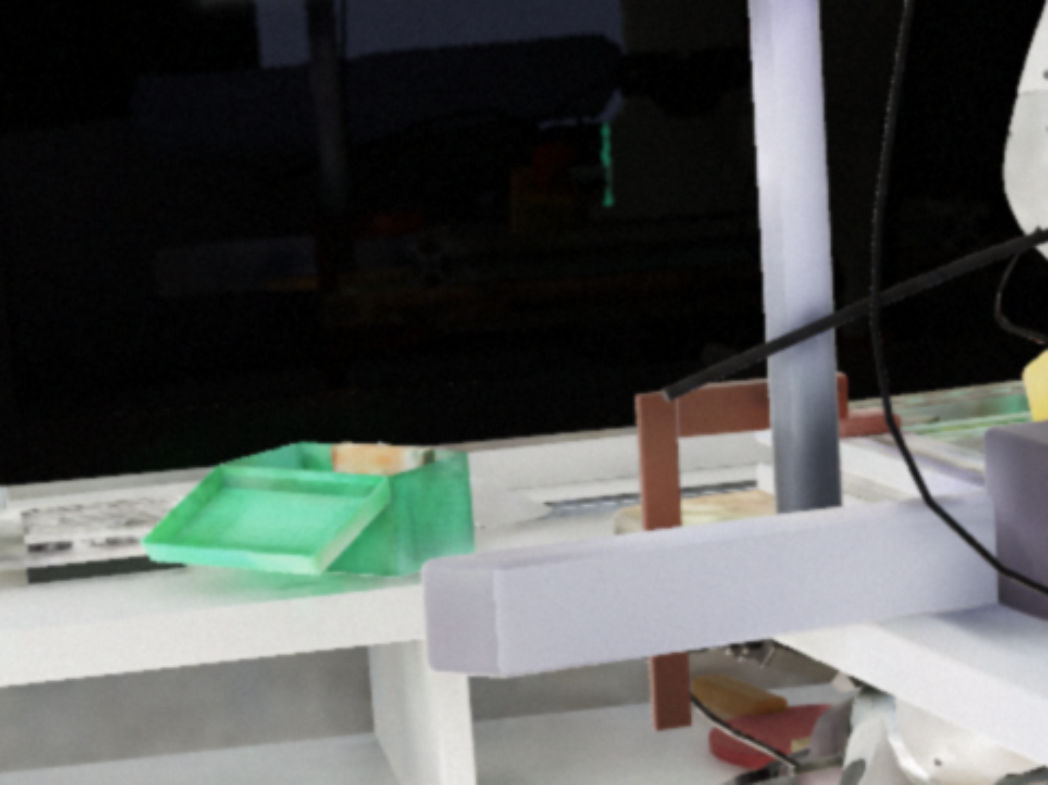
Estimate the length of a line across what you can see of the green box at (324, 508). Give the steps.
Physical size ≈ 18.5 cm
Opposite edges: (178, 502), (473, 516)
Size in the image = √((473 − 178)² + (516 − 502)²) = 295 px
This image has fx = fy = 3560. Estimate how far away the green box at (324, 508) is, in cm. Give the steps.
Distance from the camera = focal length × physical size ÷ size in the image = 3560 × 18.5 ÷ 295 = 223.3 cm
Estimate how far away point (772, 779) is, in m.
2.149
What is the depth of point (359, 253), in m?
2.381
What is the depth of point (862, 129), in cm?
242.6
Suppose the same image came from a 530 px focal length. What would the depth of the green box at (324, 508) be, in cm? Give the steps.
Distance from the camera = focal length × physical size ÷ size in the image = 530 × 18.5 ÷ 295 = 33.2 cm
